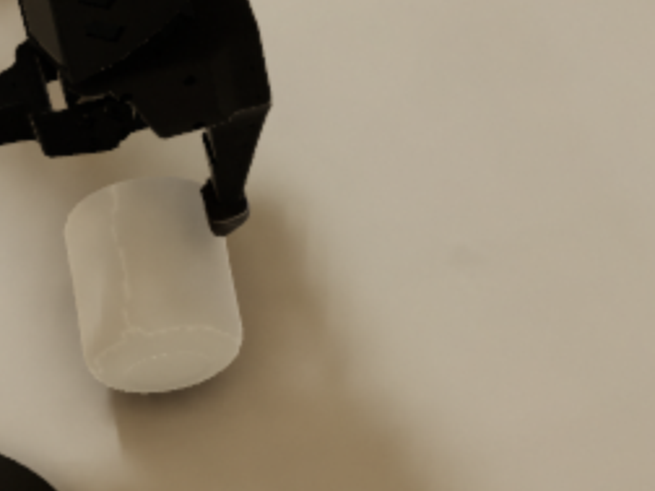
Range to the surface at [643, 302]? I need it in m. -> 1.31 m
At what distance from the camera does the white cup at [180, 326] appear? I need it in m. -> 1.23 m
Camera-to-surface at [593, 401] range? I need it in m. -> 1.29 m
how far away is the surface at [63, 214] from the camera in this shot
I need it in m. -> 1.31 m
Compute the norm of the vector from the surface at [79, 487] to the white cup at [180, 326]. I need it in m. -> 0.07 m
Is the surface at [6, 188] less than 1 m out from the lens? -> nope
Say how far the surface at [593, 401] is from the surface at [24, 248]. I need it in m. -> 0.21 m
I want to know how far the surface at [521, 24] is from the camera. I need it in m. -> 1.36 m
